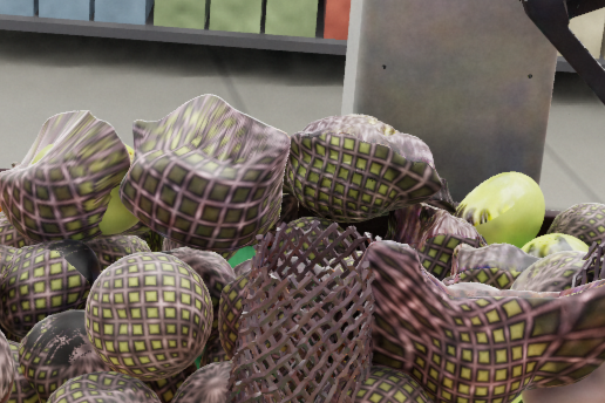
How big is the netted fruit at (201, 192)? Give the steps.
Actual size ≈ 9.1 cm
Opposite edges: (190, 248), (220, 98)
Size in the image = √((220 − 190)² + (248 − 98)²) = 153 px
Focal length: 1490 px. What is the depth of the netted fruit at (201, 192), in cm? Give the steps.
Distance = focal length × actual size / size in the image = 1490 × 9.1 / 153 = 88.6 cm
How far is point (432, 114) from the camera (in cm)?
139.3
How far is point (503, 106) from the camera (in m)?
1.392
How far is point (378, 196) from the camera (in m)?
1.071
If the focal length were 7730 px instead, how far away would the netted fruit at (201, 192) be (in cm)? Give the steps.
Distance = focal length × actual size / size in the image = 7730 × 9.1 / 153 = 459.8 cm
